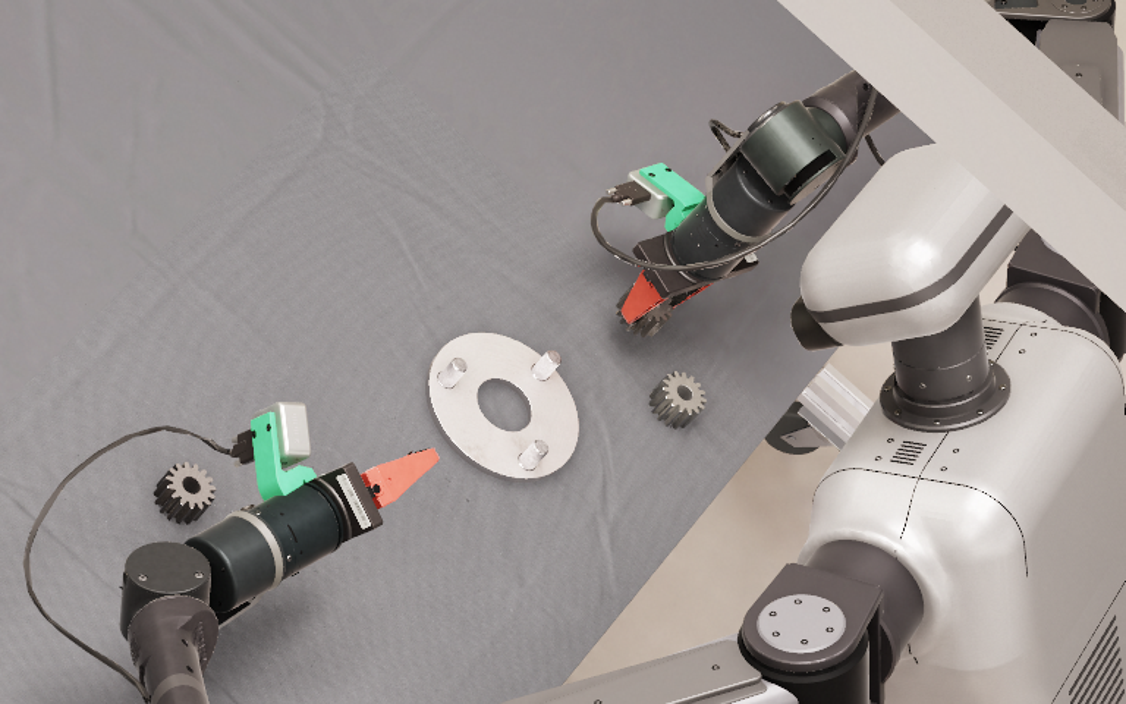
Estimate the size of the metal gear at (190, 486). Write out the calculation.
Real size: about 4.4 cm
Edges: (167, 513), (205, 469)
Size in the image = sqrt((205 - 167)^2 + (513 - 469)^2) = 58 px
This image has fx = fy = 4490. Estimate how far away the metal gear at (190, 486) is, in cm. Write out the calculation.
Distance = focal length * real size / size in the image = 4490 * 4.4 / 58 = 340.6 cm
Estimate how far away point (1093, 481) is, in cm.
321.8
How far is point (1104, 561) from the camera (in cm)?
327.2
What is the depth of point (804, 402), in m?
5.040
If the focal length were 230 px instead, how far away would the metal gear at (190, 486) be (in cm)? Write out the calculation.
Distance = focal length * real size / size in the image = 230 * 4.4 / 58 = 17.4 cm
